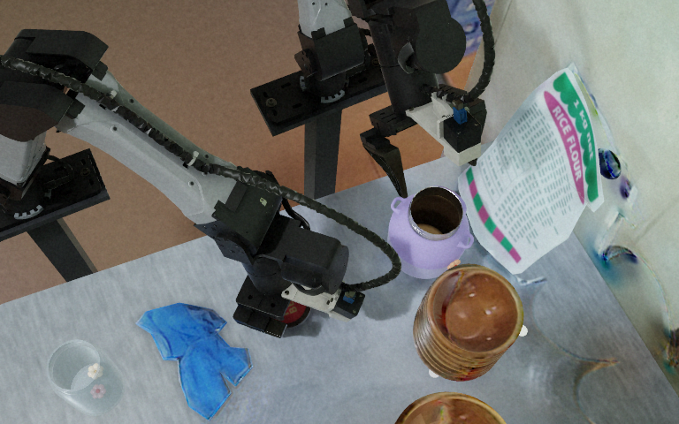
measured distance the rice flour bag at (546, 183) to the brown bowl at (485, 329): 21 cm
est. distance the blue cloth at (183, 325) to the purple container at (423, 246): 33 cm
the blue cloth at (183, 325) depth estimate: 104 cm
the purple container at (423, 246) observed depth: 100 cm
